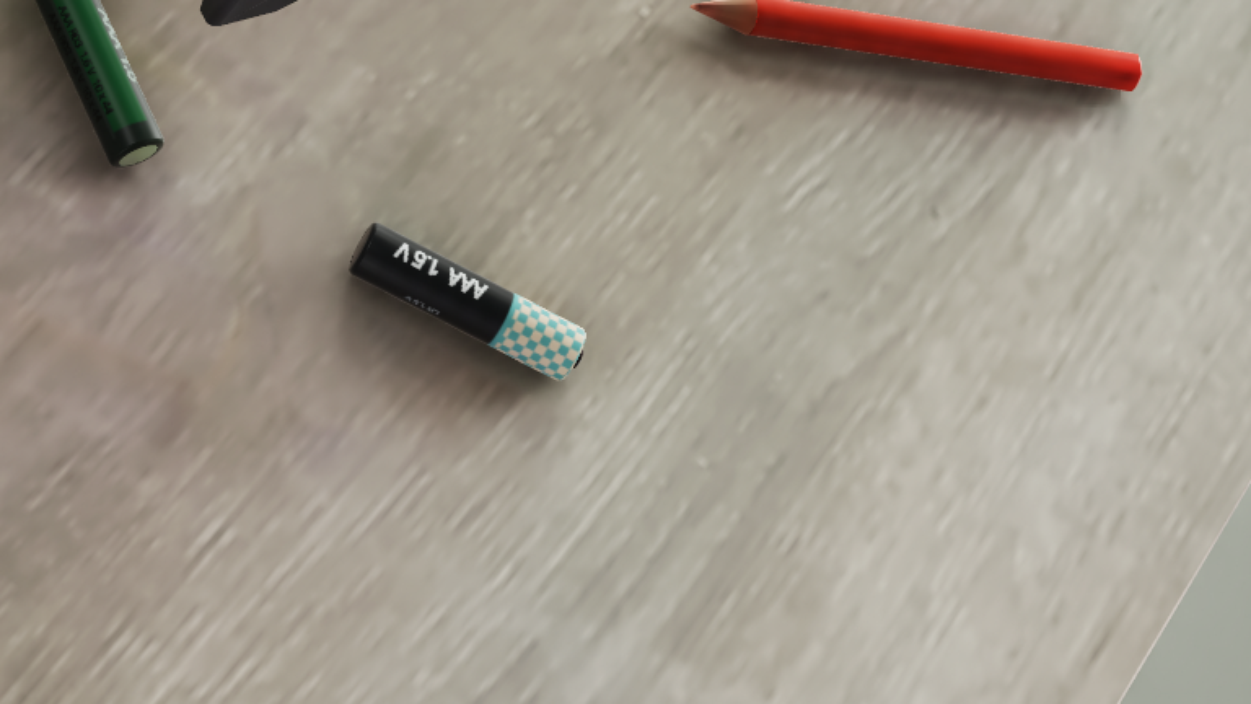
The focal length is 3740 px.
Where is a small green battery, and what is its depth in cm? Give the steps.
Location: (105, 105)
Edges: (74, 87), (128, 63)
Span in the image = √((128 − 74)² + (87 − 63)²) = 59 px
Real span ≈ 1.0 cm
Distance = focal length × real span ÷ span in the image = 3740 × 1.0 ÷ 59 = 63.4 cm
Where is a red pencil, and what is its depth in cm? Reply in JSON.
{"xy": [875, 33], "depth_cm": 72.0}
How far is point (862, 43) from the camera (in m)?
0.720
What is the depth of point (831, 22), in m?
0.717
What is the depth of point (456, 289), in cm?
65.5
